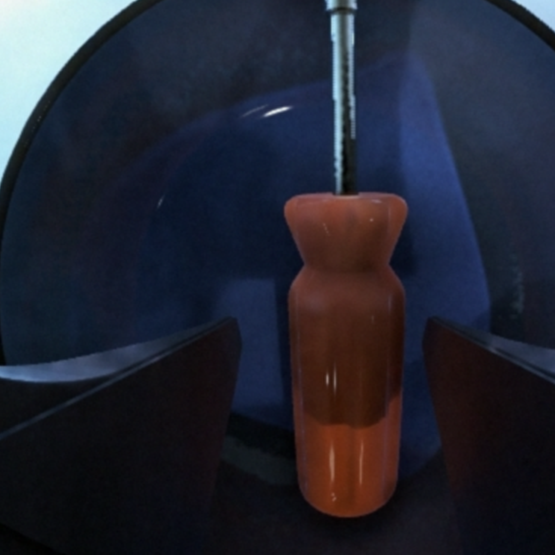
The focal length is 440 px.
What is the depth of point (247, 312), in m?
0.15
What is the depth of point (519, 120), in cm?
12.1
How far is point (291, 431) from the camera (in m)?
0.14
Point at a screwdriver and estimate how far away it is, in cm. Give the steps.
Position in the image: (351, 354)
Edge pixels: (296, 195), (397, 195)
Size in pixels = 397 - 296 = 101 px
True size ~ 2.5 cm
Distance from the camera = focal length * true size / size in pixels = 440 * 2.5 / 101 = 10.9 cm
